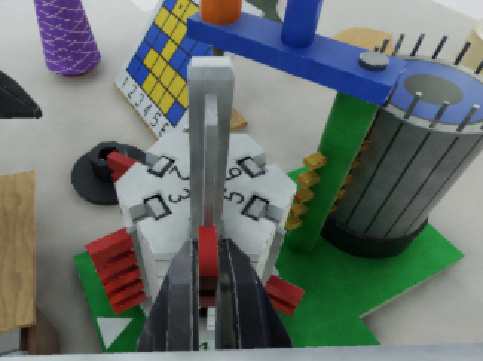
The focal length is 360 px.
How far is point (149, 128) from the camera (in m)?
0.359
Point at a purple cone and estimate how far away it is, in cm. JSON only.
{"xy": [76, 54], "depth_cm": 40.1}
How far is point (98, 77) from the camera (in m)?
0.429
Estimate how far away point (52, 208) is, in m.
0.302
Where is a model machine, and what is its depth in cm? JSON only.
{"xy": [379, 241], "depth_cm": 23.9}
